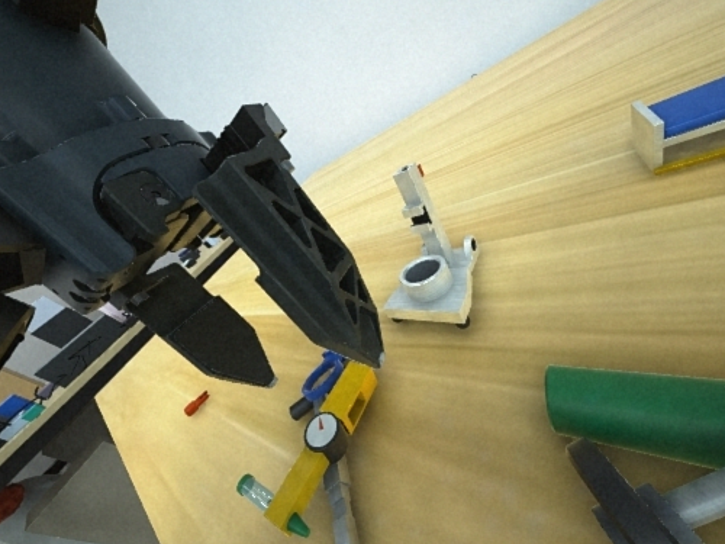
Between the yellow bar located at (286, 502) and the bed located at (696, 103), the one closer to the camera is the yellow bar.
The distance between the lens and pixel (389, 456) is 161 mm.
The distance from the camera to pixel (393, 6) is 783 mm.
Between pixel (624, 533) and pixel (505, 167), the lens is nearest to pixel (624, 533).
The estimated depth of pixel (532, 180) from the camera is 276 mm.
